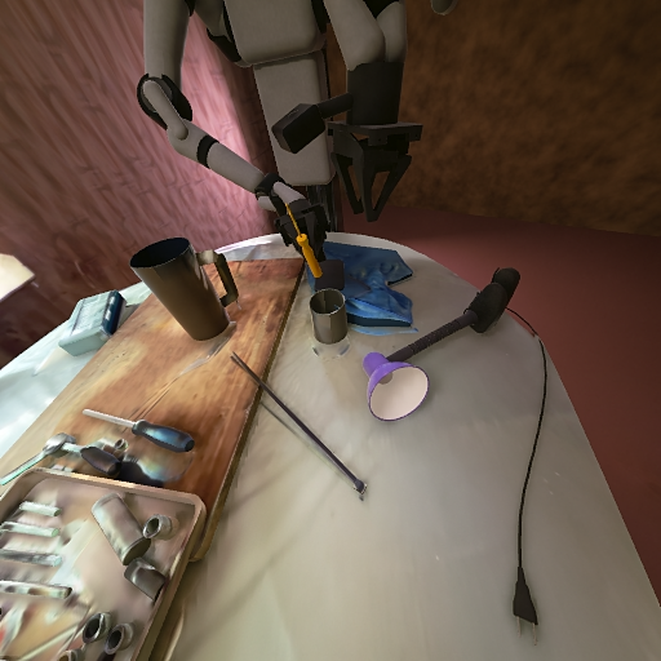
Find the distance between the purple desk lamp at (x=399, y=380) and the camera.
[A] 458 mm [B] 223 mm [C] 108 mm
A
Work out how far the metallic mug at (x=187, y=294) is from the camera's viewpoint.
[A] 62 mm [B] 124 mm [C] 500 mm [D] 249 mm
C
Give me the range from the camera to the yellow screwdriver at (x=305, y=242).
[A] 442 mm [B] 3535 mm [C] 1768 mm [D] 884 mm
A
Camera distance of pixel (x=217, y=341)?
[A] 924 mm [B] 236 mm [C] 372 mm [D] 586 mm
D
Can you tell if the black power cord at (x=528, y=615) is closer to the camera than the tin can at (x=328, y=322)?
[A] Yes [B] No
A
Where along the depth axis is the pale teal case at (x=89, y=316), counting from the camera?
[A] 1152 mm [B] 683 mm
B
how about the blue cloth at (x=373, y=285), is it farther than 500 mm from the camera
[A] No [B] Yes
B
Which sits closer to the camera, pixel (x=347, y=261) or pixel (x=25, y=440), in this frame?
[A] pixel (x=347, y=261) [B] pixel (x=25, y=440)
B
